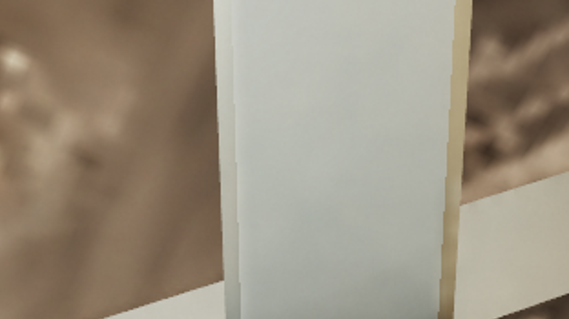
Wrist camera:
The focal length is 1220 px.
Input: Which sits in front relative to the camera, the point at (502, 228) or the point at (438, 61)?
Output: point at (438, 61)
Input: What distance is the point at (405, 117) from the camera at? Give it in centimeters. Just the number.
Output: 8.3
Input: Is distance camera to the point at (279, 316) smaller than 6.8 centimeters? Reply YES or NO.
Output: NO
Input: If you measured straight from the point at (405, 117) to the point at (460, 33) with a ruler, what would you get? Give it in centimeters. Just the number.
Output: 0.7
